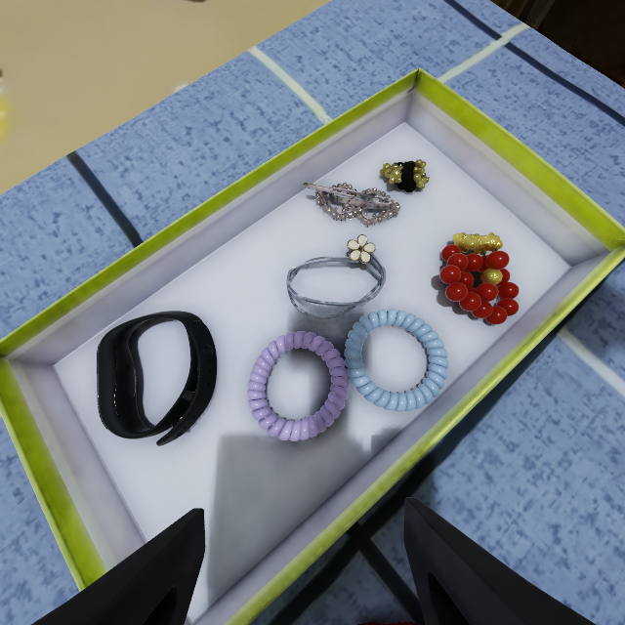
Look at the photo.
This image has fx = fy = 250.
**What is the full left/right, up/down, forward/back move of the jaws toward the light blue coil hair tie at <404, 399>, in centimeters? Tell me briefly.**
Go 4.9 centimetres right, 1.2 centimetres up and 5.6 centimetres forward.

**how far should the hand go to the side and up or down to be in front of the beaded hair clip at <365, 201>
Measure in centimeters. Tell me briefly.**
That's 3.5 centimetres right and 12.2 centimetres up.

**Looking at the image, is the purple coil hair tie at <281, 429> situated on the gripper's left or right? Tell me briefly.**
I'm going with left.

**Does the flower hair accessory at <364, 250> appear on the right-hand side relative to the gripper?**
Yes.

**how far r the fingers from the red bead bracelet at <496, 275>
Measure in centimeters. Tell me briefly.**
About 14.3 centimetres.

